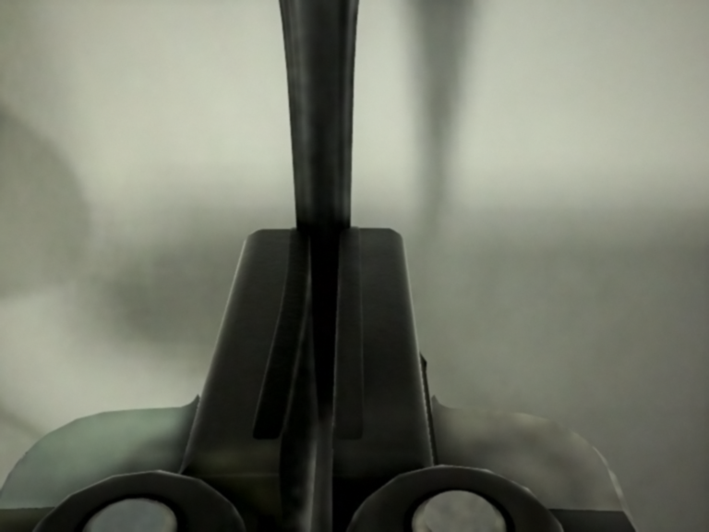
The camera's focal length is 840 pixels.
> Can you tell how far the point at column 406, row 336 is from the camera? Answer in a sentence.
I'd estimate 6.5 cm.
> From where this photo was taken, how far away is the point at column 30, row 368? Answer in a sentence.
The point at column 30, row 368 sits about 19.2 cm away.
> Camera-to-point at column 308, row 320 range? Tell me briefly.
7.4 cm or so.
> I'd like the distance from the camera to the point at column 9, row 134. Tell me briefly.
Roughly 16.6 cm from the viewpoint.
